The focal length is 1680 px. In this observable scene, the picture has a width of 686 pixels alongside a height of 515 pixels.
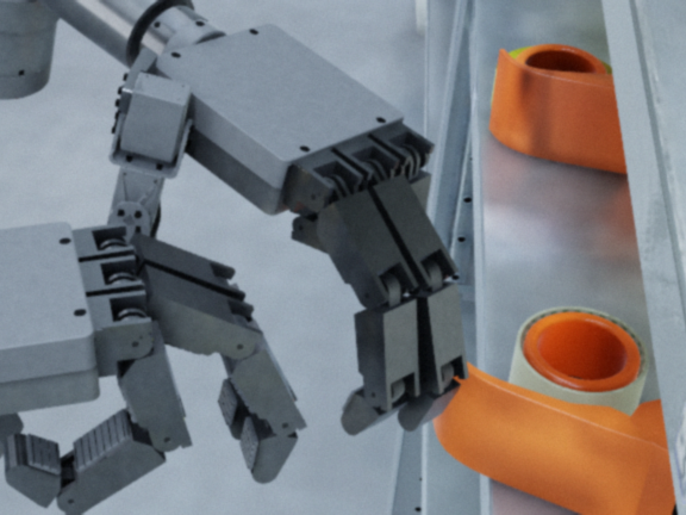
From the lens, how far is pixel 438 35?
211.7cm

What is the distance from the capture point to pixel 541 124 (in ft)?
4.099

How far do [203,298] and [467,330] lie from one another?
982 mm

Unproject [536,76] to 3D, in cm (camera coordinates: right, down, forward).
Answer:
(14.2, -13.2, 122.8)

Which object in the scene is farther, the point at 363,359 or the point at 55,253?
the point at 363,359

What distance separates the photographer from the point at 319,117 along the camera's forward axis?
33.43 inches

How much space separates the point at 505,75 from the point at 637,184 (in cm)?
65.3

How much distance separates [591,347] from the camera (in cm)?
106.1

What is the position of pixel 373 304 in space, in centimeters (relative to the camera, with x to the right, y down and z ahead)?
(1.5, 2.3, 80.4)

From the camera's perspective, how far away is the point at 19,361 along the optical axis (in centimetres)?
68.3

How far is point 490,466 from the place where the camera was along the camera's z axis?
99.7cm

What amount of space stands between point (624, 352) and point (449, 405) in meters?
0.120

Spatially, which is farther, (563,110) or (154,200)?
(563,110)

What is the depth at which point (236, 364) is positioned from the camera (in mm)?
757

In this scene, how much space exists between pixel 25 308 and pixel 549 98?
619mm

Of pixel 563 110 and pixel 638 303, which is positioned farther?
pixel 563 110

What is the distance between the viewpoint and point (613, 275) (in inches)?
45.91
